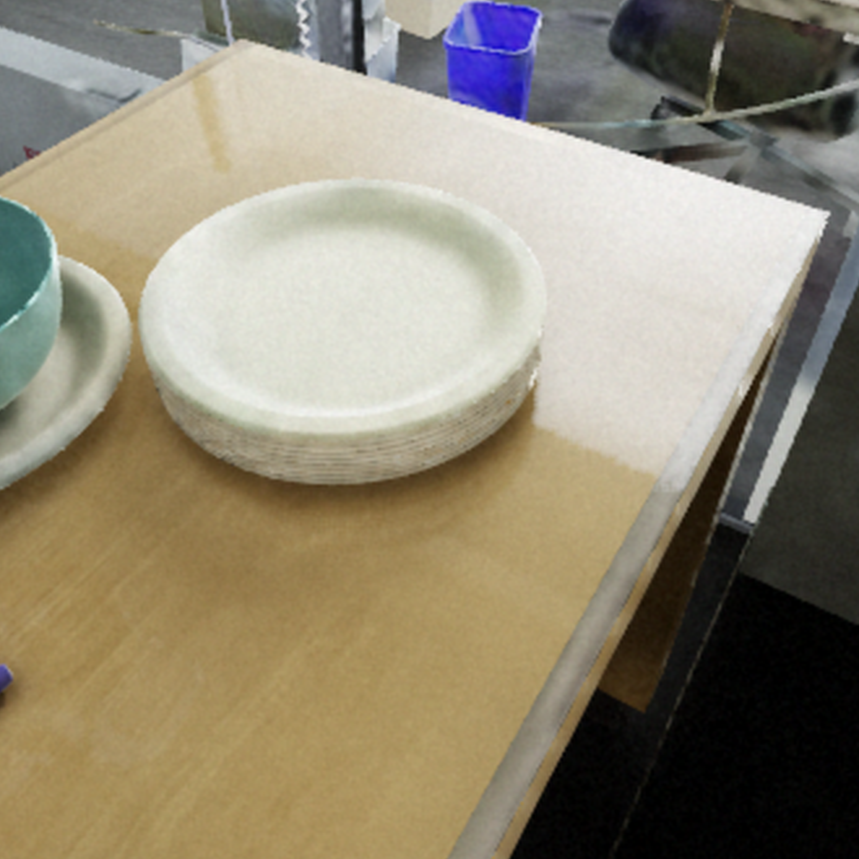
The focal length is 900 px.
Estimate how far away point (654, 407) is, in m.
0.50
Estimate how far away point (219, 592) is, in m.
0.42
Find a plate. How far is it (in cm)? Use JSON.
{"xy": [422, 321], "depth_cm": 50.3}
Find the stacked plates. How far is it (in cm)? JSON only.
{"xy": [243, 449], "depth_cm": 43.9}
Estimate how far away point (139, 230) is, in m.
0.62
